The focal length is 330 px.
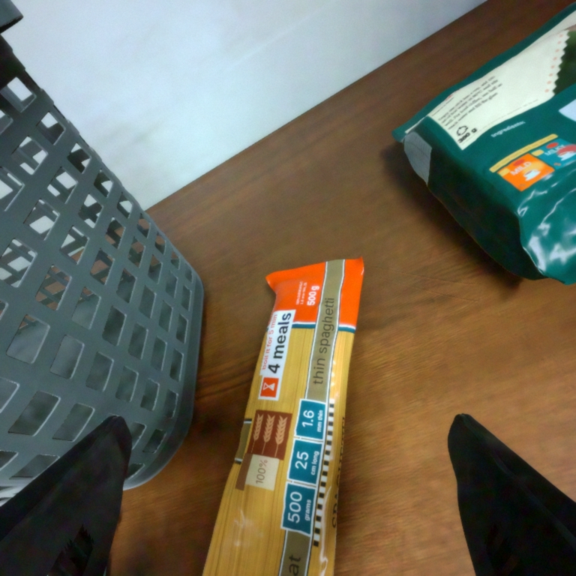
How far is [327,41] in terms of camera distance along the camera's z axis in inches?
18.48

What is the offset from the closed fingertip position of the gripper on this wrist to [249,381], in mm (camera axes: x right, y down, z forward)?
(-34, 40, 190)

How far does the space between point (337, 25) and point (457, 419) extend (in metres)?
0.544

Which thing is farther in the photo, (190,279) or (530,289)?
(190,279)

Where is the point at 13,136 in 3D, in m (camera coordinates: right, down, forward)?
(-0.159, -0.088, 0.190)

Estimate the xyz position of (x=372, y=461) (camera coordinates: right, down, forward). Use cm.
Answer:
(5.6, 11.5, 21.5)

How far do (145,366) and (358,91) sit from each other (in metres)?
0.483

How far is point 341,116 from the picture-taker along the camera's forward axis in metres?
0.474

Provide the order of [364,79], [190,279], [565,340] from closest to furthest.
[565,340] < [190,279] < [364,79]

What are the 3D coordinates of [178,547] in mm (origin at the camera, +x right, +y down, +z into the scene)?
(-81, 192, 242)

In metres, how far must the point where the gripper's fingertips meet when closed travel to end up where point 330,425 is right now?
0.123

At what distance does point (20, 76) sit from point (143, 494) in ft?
1.058

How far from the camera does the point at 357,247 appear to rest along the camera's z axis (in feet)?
1.060

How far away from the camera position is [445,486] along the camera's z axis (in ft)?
0.627

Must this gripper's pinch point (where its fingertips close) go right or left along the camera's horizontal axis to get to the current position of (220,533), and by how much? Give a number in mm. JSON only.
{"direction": "left", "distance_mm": 43}

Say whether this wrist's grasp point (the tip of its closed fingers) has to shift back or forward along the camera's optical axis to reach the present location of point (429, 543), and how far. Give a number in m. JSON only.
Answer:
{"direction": "forward", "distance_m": 0.077}

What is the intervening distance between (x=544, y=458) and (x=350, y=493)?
0.112m

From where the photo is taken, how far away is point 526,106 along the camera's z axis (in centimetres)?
22.7

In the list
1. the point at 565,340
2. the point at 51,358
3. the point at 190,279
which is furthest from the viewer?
the point at 190,279

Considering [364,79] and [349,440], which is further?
[364,79]

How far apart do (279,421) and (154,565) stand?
0.487 ft

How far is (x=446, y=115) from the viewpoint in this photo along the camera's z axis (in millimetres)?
256

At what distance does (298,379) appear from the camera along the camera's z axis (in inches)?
9.29

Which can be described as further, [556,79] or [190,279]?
[190,279]

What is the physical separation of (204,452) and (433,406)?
0.613ft

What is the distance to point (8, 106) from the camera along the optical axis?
192mm

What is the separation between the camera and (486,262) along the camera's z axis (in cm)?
25.5
